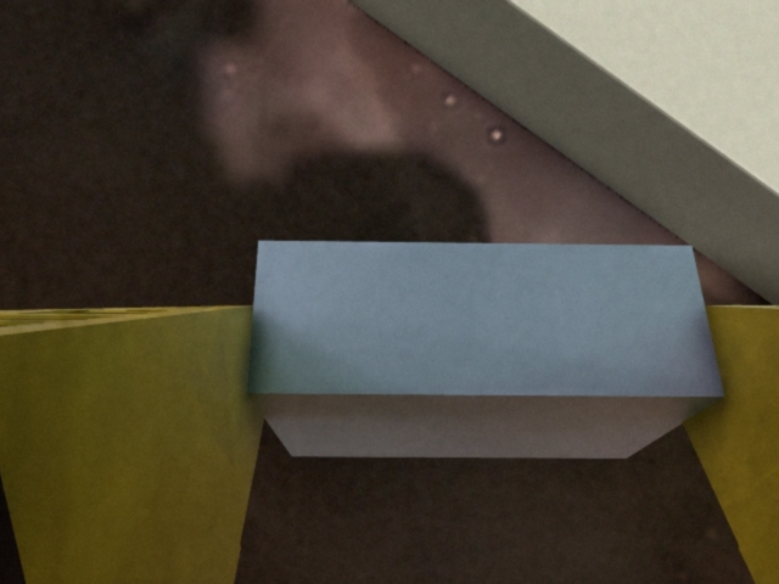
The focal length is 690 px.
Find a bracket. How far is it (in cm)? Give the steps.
Position in the image: (377, 383)
Opposite edges: (250, 348), (714, 353)
Size in pixels = sqrt((714 - 250)^2 + (353 - 348)^2) = 464 px
Real size ≈ 5.5 cm
Distance = focal length * real size / size in pixels = 690 * 5.5 / 464 = 8.2 cm
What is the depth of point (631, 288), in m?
0.09
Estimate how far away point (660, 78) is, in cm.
12.7
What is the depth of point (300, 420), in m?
0.09
